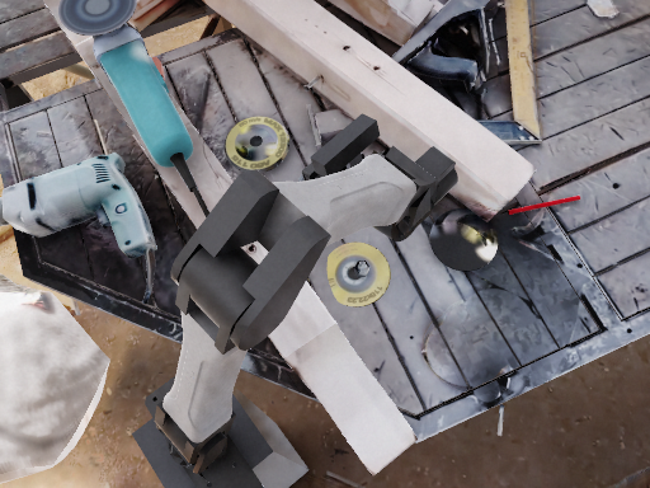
**Question:** Camera-to-yellow square ruler @ (519, 79) range (cm)? Answer in a sentence.
**Answer:** The yellow square ruler @ (519, 79) has a depth from the camera of 95.9 centimeters.

**Question:** Quick one: depth of the electric drill @ (79, 193) (cm)? Answer in a sentence.
**Answer:** The camera sees the electric drill @ (79, 193) at a depth of 85.0 centimeters.

**Question:** depth of the yellow sanding disc @ (375, 285)
[cm] Answer in a sentence.
**Answer:** The distance from the camera to the yellow sanding disc @ (375, 285) is 84.4 centimeters.

**Question:** Camera-to-yellow grinder disc @ (252, 159) range (cm)? Answer in a sentence.
**Answer:** In camera coordinates, the yellow grinder disc @ (252, 159) has a depth of 92.8 centimeters.

**Question:** Could you check if the light wooden beam @ (367, 428) is closer to the camera than 40 centimeters?
**Answer:** No

**Question:** the depth at the spot at pixel (314, 369) (cm)? Answer in a sentence.
**Answer:** The picture puts the spot at pixel (314, 369) at a depth of 67.3 centimeters.

**Question:** Could you figure out which of the spot at pixel (333, 233) and the spot at pixel (410, 198) is farther away? Answer in a sentence.
**Answer:** Of the spot at pixel (333, 233) and the spot at pixel (410, 198), the one sitting further away is the spot at pixel (410, 198).

